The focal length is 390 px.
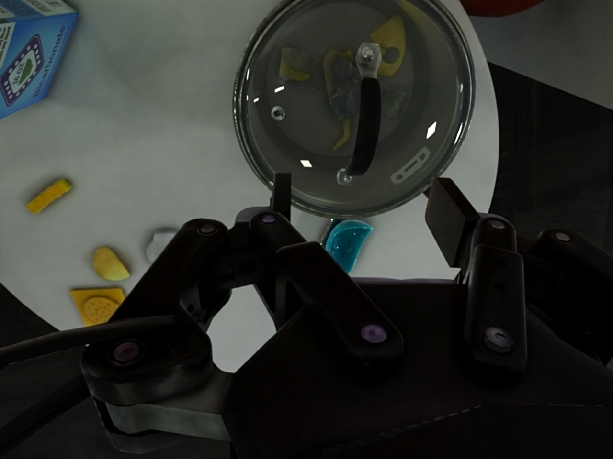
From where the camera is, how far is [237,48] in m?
0.349

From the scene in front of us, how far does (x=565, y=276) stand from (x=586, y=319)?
0.017m

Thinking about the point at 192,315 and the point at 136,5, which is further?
the point at 136,5

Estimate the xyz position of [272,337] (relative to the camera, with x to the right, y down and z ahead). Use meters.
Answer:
(-0.007, 0.024, 0.086)

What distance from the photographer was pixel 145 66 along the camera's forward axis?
0.354 metres

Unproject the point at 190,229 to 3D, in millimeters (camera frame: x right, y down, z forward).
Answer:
(-34, 0, 115)

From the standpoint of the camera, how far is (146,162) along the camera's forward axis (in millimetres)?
403

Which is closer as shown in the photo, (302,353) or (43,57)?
(302,353)

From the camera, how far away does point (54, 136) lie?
15.18 inches

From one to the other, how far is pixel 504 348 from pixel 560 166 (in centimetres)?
137.0

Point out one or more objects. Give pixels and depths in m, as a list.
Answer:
- glass pot lid (397, 73): 0.257 m
- toy food (104, 267): 0.459 m
- yellow toy fry (57, 187): 0.402 m

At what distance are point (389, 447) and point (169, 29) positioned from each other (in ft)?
1.243

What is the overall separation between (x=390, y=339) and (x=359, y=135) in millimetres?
175

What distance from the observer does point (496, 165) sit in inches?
16.45

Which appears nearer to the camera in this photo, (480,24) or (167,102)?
(167,102)

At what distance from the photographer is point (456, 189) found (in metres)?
0.153

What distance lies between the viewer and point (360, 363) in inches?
2.92

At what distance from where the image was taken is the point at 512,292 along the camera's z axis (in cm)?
9.0
